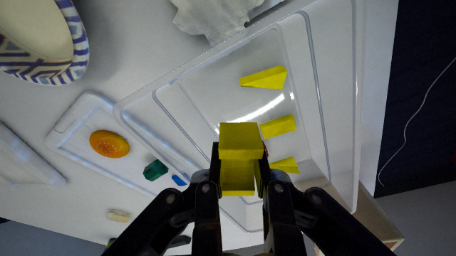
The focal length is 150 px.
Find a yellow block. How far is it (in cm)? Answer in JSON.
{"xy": [281, 124], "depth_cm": 26.4}
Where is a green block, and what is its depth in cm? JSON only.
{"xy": [160, 169], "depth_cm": 31.3}
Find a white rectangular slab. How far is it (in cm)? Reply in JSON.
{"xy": [16, 163], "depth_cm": 31.8}
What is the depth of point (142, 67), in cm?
22.1
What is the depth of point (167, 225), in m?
0.09
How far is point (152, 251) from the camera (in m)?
0.07
